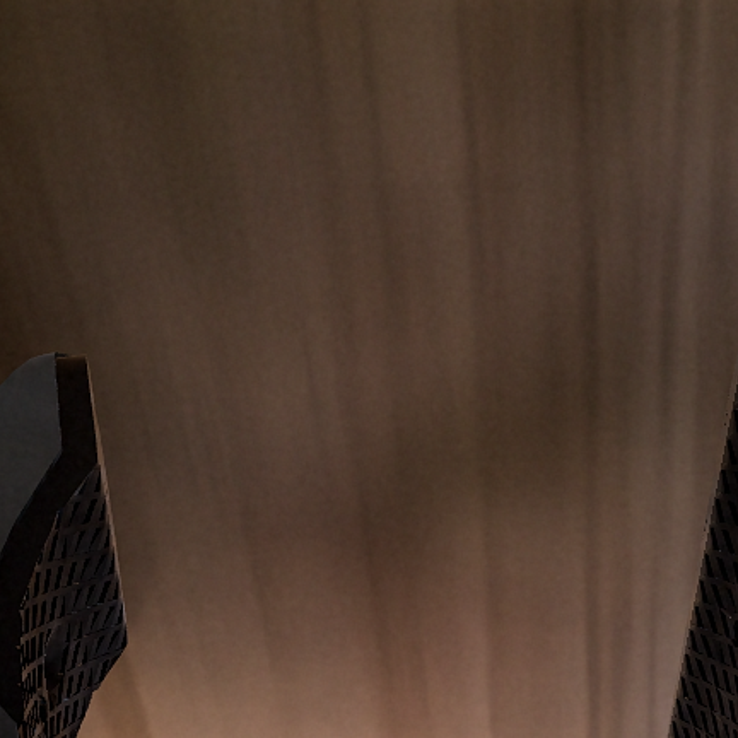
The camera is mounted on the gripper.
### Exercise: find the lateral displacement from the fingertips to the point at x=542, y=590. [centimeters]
2.4 cm to the right

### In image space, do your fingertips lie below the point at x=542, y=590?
no

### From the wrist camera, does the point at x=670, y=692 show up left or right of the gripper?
right

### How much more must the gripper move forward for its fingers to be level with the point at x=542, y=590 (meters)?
0.097 m

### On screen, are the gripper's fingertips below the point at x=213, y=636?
no

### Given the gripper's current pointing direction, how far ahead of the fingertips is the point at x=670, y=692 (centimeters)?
9.5 cm

